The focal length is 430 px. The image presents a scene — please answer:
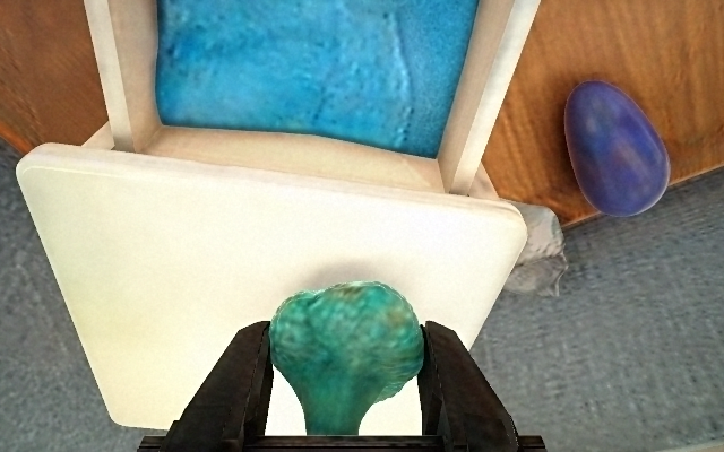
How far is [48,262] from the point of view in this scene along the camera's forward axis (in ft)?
0.772

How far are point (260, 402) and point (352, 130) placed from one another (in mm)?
99

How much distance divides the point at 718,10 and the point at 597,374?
0.174 metres

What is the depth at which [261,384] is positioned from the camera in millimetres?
116

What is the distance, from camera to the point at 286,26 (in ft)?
0.506

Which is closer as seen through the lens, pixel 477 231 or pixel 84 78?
pixel 477 231

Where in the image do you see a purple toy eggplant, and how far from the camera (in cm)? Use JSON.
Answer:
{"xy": [600, 120], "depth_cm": 19.0}

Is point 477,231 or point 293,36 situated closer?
point 477,231

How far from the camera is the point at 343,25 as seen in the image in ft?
0.502

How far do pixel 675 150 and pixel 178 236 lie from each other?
0.250m

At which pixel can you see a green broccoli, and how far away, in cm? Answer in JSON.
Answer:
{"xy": [370, 336], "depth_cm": 12.1}

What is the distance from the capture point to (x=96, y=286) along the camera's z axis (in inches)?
5.93

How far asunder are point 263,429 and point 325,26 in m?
0.134

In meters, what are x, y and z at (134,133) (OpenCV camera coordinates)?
(-0.071, -0.029, 0.135)

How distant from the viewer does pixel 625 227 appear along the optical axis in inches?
10.48

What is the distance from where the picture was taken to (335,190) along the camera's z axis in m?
0.129

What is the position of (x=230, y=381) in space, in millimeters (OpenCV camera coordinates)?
(-35, 41, 115)

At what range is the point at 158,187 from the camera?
0.125 metres
